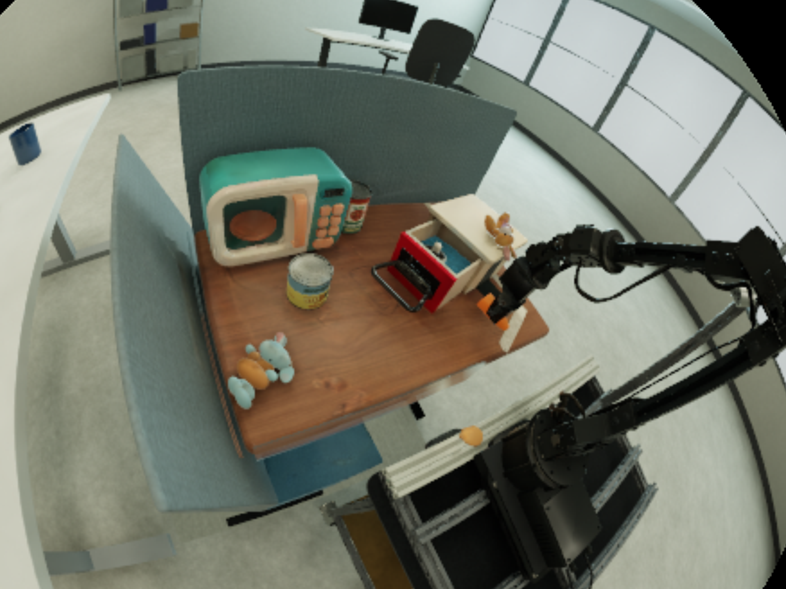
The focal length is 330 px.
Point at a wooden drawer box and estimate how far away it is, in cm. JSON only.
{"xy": [483, 243], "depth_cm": 50.9}
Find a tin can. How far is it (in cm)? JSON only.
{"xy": [304, 291], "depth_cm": 45.3}
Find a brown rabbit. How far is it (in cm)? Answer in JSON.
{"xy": [496, 227], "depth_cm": 50.4}
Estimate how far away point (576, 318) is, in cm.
168.6
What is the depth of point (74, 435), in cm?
81.7
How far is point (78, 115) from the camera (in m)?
0.627
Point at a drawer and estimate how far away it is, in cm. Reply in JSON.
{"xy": [419, 272], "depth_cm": 50.7}
